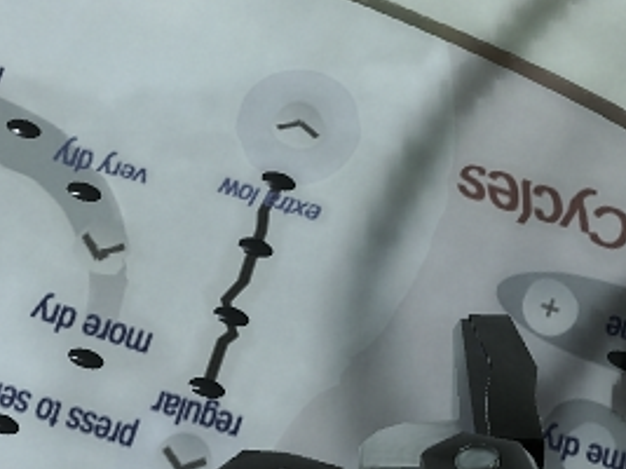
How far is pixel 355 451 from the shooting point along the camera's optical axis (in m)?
0.213

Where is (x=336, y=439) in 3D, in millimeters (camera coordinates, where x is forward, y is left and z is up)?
(214, -4, -34)

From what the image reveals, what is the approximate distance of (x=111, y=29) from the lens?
23.0 cm

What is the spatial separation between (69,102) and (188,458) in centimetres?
6.5

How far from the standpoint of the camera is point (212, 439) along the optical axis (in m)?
0.214

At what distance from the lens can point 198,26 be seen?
0.753 feet

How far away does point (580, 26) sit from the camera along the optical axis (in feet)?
0.752

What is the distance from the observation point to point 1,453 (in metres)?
0.215

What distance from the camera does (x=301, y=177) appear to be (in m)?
0.223

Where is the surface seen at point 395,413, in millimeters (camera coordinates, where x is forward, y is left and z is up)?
(214, -14, -30)

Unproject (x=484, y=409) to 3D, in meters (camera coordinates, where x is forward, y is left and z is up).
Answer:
(0.140, -0.019, -0.019)

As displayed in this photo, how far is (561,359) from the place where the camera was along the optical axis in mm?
215

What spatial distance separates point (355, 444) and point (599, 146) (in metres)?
0.067

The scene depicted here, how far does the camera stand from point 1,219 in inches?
8.73
